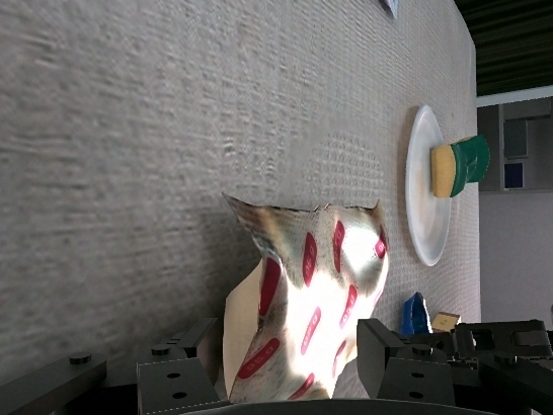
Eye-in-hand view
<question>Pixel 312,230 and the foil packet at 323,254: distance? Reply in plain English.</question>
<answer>As the crow flies, pixel 312,230 to the foil packet at 323,254 is 1.3 centimeters.</answer>
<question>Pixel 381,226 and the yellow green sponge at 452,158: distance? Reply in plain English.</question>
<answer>As the crow flies, pixel 381,226 to the yellow green sponge at 452,158 is 25.5 centimeters.</answer>
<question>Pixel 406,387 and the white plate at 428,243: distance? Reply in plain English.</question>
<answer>As the crow flies, pixel 406,387 to the white plate at 428,243 is 39.8 centimeters.</answer>
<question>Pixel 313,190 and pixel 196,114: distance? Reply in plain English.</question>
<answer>As the crow flies, pixel 313,190 to pixel 196,114 is 9.8 centimeters.</answer>
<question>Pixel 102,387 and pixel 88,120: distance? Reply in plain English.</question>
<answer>As the crow flies, pixel 102,387 to pixel 88,120 is 7.9 centimeters.</answer>
